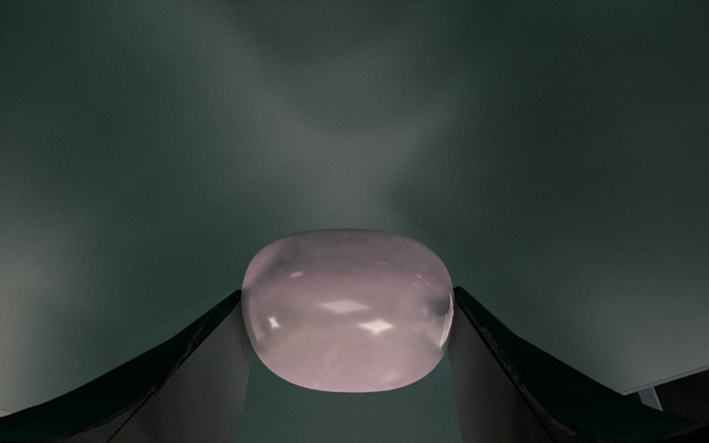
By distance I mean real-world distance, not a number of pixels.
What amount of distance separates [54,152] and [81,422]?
131 mm

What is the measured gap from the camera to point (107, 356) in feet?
0.929

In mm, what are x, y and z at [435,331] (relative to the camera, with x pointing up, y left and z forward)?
(-24, -18, 137)

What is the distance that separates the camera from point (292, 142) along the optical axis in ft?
0.618

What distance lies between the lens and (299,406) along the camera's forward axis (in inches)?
13.44

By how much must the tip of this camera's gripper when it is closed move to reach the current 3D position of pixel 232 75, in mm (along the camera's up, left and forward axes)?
(54, 31, 20)

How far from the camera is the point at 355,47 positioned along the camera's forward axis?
0.163 meters

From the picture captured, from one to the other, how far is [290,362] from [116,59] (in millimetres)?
90

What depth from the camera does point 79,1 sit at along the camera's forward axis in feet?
0.486

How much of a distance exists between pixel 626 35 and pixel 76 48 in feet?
0.471

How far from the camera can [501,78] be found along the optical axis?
175mm

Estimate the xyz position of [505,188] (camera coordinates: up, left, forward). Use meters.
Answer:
(0.011, -0.051, 0.211)

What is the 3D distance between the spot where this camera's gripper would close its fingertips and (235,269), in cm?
10.0

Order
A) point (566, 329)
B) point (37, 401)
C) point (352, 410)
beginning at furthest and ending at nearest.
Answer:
point (352, 410), point (37, 401), point (566, 329)

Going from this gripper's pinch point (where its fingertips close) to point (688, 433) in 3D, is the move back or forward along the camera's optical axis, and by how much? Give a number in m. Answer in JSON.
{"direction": "back", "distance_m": 0.104}

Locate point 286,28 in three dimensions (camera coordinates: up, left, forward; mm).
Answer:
(49, 17, 157)

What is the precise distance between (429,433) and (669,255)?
0.198m

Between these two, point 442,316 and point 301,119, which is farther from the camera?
point 301,119

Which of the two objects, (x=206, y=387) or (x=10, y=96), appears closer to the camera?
(x=206, y=387)

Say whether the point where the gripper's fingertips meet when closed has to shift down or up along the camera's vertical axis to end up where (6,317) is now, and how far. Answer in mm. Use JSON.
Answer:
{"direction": "down", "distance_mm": 24}

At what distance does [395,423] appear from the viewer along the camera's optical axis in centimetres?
37.1

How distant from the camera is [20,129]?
6.97 inches

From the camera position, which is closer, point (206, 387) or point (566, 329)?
point (206, 387)

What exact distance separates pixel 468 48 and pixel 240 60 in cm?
6.1

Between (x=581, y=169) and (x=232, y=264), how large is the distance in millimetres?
128

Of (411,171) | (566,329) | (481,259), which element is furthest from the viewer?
(566,329)

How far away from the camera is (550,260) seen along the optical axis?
0.247 m
